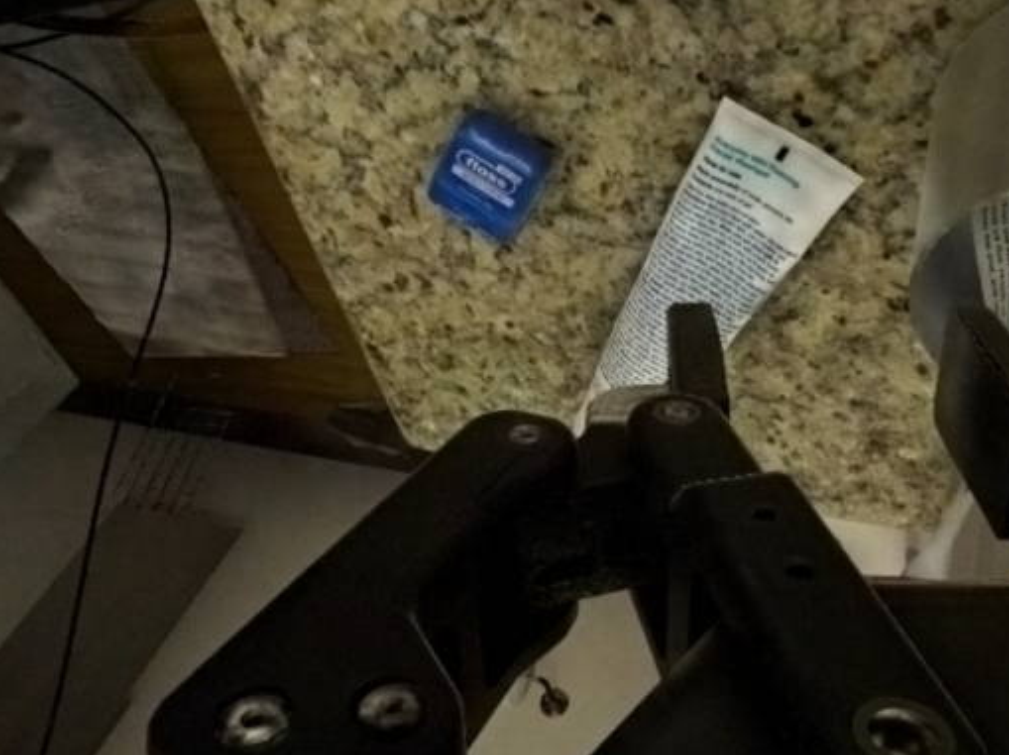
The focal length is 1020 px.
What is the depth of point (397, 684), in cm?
7.9
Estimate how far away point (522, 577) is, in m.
0.119
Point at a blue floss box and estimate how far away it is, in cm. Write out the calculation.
Position in the image: (476, 193)
Endpoints: (446, 149), (533, 201)
Size in the image = √((533 - 446)² + (201 - 149)²) = 101 px
Real size ≈ 4.0 cm
Distance from the camera = focal length × real size / size in the image = 1020 × 4.0 / 101 = 40.4 cm
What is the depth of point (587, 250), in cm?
44.9
